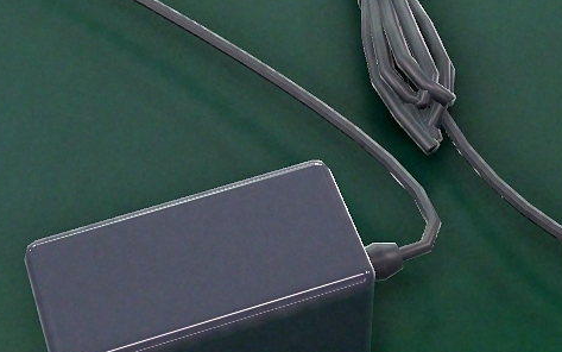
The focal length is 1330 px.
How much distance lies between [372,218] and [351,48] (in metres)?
0.045

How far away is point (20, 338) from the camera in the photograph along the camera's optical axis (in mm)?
255

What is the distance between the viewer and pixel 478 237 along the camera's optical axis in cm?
26.6

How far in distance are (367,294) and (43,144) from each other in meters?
0.094

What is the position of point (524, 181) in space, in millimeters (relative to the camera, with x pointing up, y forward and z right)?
(-1, 273, 50)

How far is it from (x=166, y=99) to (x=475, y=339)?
8.6cm

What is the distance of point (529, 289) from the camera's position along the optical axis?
259 millimetres

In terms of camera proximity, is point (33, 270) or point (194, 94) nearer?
point (33, 270)

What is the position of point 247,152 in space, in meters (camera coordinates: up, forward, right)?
(0.005, 0.279, -0.007)

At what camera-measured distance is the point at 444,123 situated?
10.67 inches

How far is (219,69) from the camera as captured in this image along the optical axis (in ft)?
0.958

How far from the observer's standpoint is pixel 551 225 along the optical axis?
0.254 metres

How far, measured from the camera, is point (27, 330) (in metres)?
0.256

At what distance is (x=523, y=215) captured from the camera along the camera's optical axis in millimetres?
258

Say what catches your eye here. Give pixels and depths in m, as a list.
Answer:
- power adapter [169, 306]: 0.213 m

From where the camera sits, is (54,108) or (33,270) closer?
(33,270)

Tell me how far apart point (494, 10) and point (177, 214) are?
110mm

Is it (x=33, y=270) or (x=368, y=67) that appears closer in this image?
(x=33, y=270)
